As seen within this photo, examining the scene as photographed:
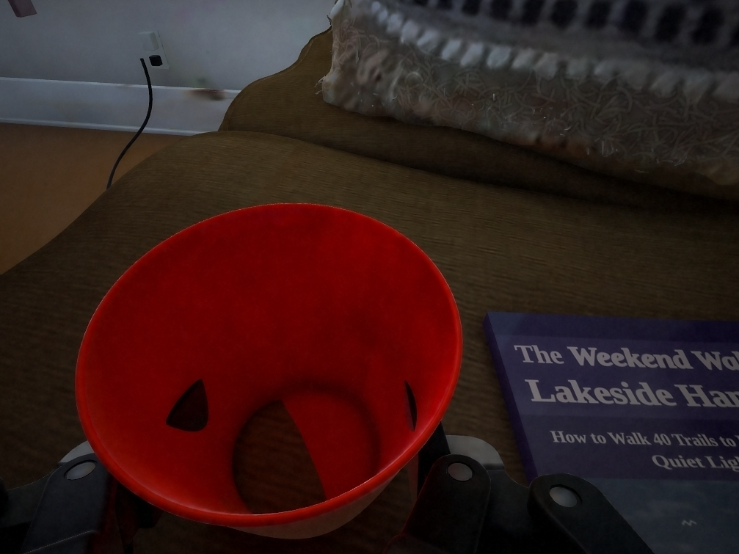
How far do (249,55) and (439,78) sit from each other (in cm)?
123.7

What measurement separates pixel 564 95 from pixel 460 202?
108mm

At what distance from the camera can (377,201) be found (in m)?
0.281

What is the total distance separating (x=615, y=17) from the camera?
0.261 metres

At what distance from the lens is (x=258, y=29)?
1.246 m

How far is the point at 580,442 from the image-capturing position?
148 millimetres

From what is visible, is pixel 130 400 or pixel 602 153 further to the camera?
pixel 602 153

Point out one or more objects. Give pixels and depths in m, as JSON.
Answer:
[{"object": "red cup", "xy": [373, 294], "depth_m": 0.117}]

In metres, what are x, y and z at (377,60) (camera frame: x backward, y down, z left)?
(-0.337, -0.188, -0.007)

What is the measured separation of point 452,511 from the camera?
6.9 centimetres

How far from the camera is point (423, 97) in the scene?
33.4cm

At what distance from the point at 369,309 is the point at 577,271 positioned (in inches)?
6.77

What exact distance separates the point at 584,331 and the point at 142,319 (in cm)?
18.8

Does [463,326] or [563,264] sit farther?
[563,264]

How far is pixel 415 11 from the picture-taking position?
308 mm

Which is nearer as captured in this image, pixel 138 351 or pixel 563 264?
pixel 138 351

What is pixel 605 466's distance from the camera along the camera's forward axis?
142mm

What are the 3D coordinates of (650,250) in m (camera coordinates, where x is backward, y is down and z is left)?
(-0.262, -0.018, -0.190)
